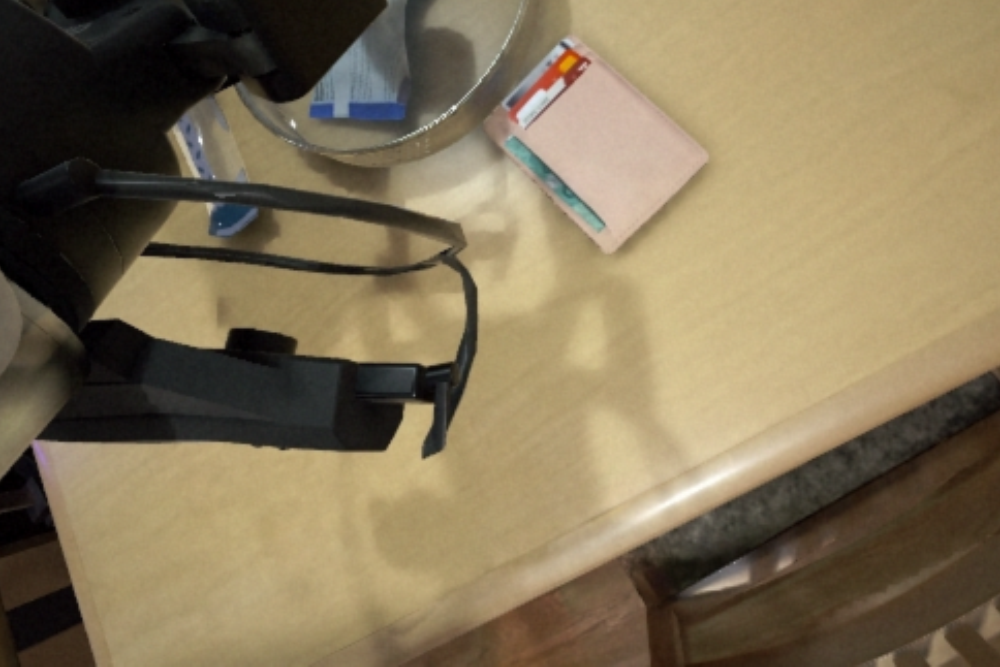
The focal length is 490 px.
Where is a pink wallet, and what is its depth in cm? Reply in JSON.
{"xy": [606, 143], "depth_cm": 26.7}
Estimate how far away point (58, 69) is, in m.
0.104
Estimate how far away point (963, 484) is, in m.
0.499
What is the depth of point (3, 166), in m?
0.094
